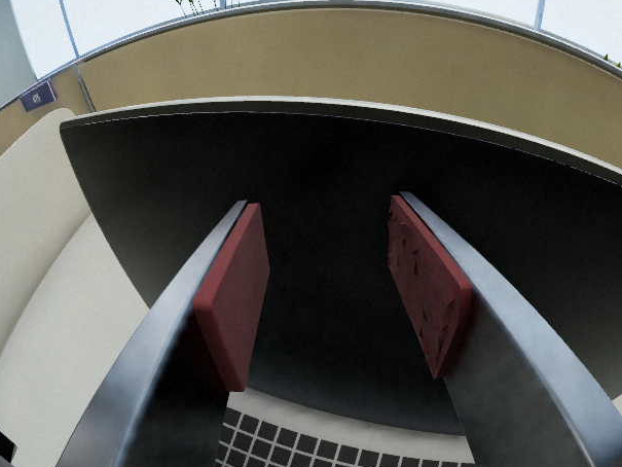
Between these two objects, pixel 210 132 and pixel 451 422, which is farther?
pixel 451 422

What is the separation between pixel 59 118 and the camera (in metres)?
0.355

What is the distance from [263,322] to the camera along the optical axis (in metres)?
0.144

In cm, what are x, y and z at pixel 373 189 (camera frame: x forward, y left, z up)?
(7.7, -1.7, 1.2)

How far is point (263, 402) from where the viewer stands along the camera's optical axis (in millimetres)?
236

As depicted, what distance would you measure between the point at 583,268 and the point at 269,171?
10.6 cm

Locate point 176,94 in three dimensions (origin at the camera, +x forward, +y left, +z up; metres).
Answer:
(0.370, 0.201, 0.206)

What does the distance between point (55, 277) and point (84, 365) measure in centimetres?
20.9

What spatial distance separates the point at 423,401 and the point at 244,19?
1.306 feet

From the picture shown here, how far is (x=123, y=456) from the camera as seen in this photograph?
0.017 metres

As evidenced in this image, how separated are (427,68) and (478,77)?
2.22 inches

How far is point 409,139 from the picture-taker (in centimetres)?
6.5

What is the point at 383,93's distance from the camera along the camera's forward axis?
0.966 ft

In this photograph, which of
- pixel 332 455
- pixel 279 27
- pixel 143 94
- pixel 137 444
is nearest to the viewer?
pixel 137 444

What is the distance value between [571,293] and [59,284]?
600 millimetres

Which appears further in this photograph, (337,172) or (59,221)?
(59,221)

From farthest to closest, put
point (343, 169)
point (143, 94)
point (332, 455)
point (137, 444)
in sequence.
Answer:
point (143, 94) → point (332, 455) → point (343, 169) → point (137, 444)

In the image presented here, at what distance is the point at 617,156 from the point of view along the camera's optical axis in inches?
8.42

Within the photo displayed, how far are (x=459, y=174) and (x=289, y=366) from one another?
0.156m

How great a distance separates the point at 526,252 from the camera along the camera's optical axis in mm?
71

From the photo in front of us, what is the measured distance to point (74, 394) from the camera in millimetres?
246

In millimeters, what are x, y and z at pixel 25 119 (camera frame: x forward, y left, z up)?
(520, 842, 338)

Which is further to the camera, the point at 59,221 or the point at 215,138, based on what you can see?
the point at 59,221
